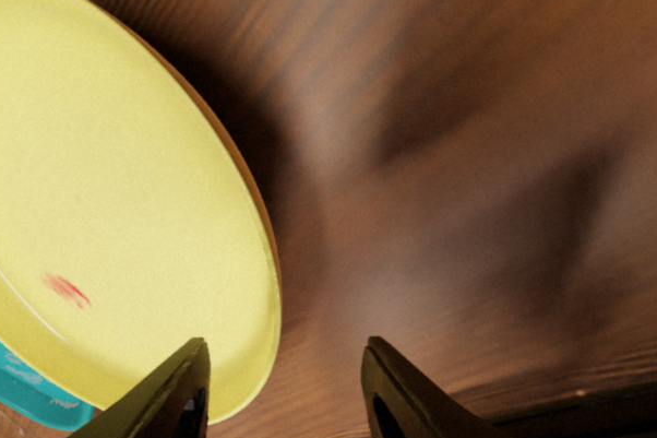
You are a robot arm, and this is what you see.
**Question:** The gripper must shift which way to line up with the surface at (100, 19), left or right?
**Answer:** left

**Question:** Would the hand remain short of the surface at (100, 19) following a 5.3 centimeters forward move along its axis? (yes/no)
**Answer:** No.

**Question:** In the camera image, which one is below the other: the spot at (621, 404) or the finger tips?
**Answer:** The spot at (621, 404).

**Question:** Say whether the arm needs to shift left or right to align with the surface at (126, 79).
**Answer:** left

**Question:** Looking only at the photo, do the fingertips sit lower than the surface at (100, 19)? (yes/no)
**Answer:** Yes.

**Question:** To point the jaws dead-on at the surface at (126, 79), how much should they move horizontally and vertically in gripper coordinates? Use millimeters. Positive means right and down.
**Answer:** [-50, -64]

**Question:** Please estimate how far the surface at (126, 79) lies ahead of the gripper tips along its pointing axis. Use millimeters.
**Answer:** 54

